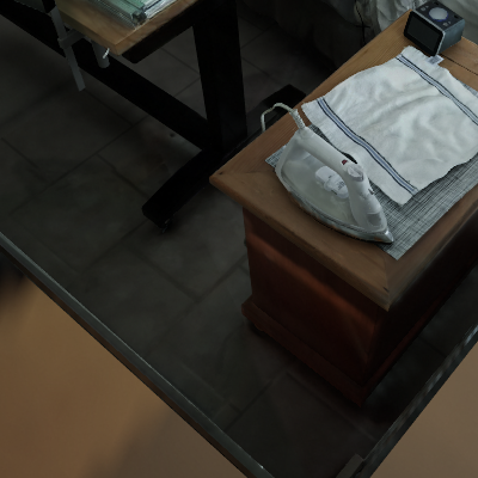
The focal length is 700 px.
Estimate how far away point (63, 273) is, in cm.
188.9
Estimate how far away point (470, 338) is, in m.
1.82
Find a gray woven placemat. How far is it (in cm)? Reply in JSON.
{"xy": [403, 230], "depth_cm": 125.5}
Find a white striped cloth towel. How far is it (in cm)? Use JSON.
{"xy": [371, 109], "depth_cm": 141.0}
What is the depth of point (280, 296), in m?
1.59
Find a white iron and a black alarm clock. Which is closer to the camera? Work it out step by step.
White iron: pixel (341, 210), depth ≈ 122.0 cm
Black alarm clock: pixel (439, 34), depth ≈ 146.7 cm
Depths: 122.0 < 146.7
Answer: white iron
